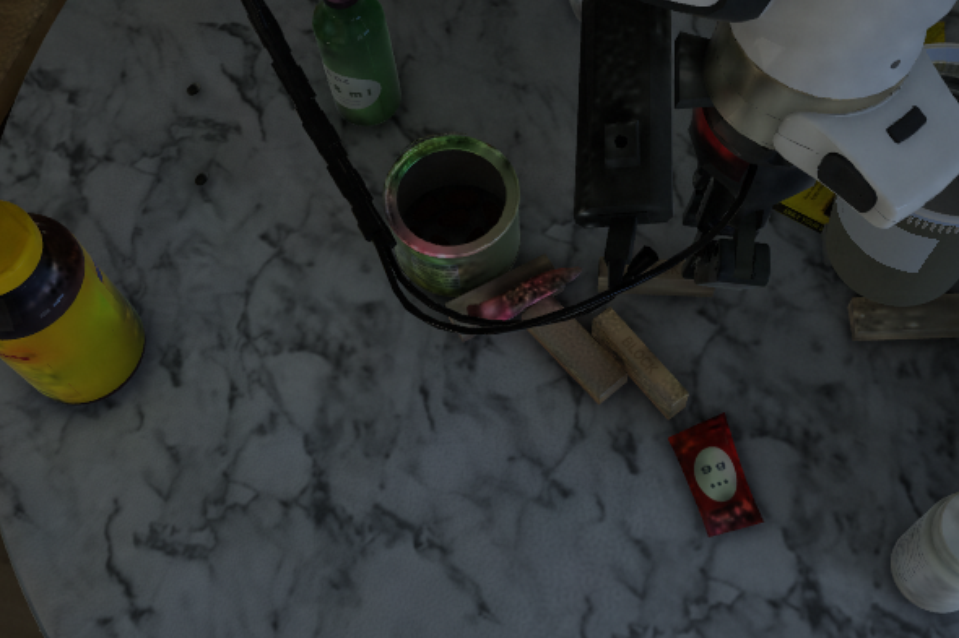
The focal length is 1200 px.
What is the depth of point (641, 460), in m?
0.74
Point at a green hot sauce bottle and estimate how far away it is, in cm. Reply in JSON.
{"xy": [340, 25], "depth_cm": 77.3}
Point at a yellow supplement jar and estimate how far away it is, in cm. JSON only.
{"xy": [67, 349], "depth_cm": 71.4}
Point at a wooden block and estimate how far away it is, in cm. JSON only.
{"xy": [875, 317], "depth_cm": 75.8}
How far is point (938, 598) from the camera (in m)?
0.66
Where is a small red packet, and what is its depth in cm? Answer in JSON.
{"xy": [704, 476], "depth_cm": 73.0}
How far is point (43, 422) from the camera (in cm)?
78.5
